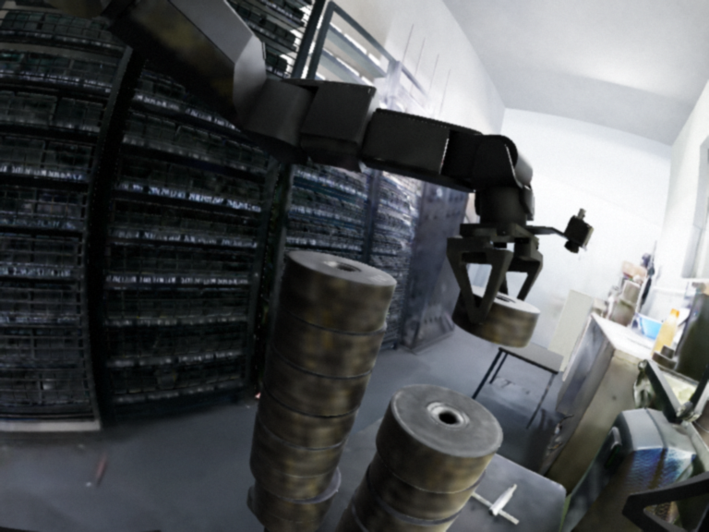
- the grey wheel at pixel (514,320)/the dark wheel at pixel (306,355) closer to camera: the dark wheel
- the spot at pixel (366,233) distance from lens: 1751 mm
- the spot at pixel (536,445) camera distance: 1359 mm
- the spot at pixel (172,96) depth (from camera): 823 mm
